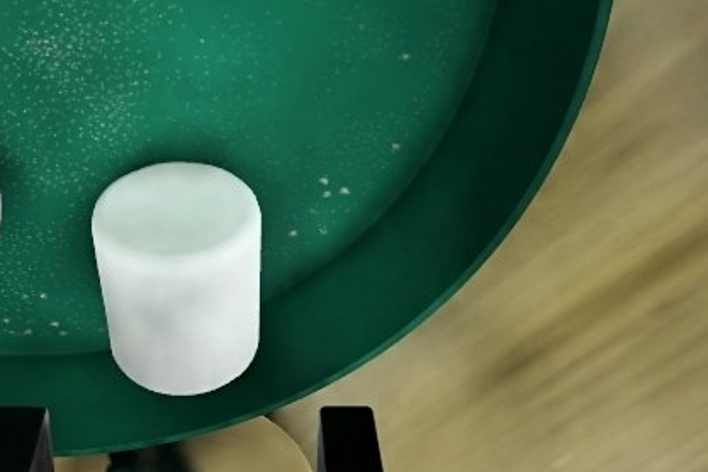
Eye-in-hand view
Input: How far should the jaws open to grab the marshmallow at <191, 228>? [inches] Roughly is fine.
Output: 1 inch.
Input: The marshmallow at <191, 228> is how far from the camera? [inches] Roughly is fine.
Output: 6 inches.
